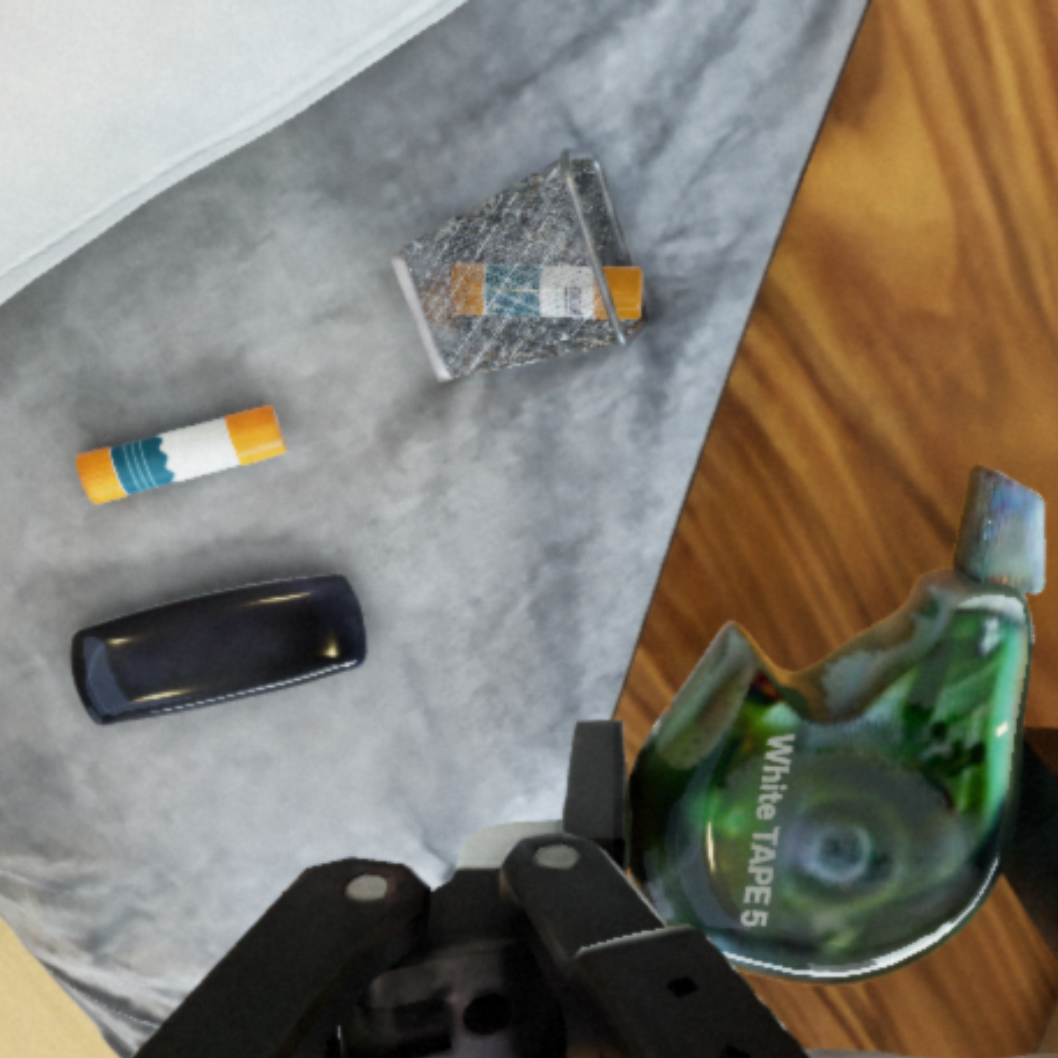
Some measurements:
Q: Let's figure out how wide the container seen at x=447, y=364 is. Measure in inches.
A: Approximately 3.6 in
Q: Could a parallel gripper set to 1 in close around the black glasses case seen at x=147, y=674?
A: No
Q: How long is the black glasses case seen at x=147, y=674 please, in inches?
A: Approximately 6.3 in
